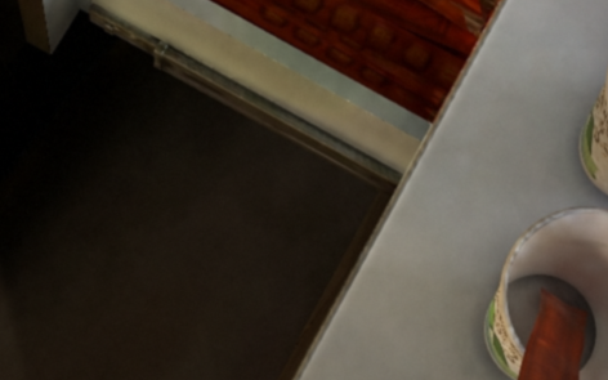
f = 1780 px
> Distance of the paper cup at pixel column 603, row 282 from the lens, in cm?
93.4 cm
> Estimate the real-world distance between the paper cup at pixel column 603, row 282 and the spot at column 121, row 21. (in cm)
37.1 cm
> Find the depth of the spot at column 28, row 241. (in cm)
182.1 cm
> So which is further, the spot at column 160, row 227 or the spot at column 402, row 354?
the spot at column 160, row 227
